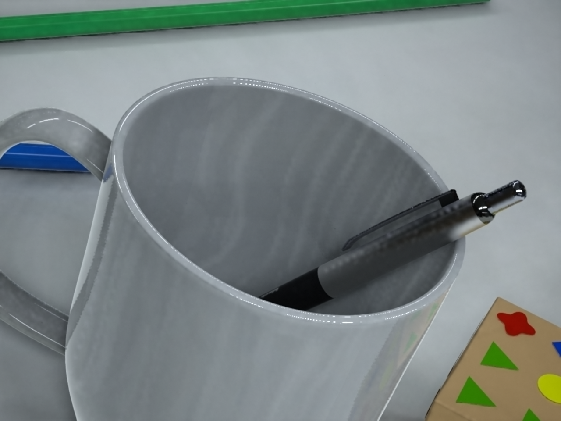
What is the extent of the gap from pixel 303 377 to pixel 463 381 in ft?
0.229

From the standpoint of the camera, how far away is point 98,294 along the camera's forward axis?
1.550ft

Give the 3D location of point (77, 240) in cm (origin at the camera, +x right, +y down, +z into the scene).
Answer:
(-6.3, 0.9, 58.6)

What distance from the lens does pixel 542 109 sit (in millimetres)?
722

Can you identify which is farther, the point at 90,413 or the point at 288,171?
the point at 288,171

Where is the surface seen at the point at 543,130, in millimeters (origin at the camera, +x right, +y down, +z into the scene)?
(99, -30, 711)

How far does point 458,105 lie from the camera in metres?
0.706

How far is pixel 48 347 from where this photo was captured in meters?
0.521

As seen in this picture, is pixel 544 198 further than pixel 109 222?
Yes

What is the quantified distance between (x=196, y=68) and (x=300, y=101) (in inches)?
6.63

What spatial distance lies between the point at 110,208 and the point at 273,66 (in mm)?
237

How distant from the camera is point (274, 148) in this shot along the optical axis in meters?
0.519

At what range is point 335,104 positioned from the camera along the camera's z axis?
0.510 metres

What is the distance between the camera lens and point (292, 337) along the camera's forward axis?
0.444 metres

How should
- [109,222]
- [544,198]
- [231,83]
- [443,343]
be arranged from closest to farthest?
[109,222] → [231,83] → [443,343] → [544,198]

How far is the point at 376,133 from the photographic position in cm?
50.8

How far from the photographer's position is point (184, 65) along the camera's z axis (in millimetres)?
673

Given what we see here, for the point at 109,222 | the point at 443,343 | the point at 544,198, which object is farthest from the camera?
the point at 544,198

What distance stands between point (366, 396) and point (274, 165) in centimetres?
8.1

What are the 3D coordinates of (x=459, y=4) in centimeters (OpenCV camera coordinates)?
(7.2, -8.3, 75.9)

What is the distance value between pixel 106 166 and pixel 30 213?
4.89 inches

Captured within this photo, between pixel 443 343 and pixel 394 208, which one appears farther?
pixel 443 343

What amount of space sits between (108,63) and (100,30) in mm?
15
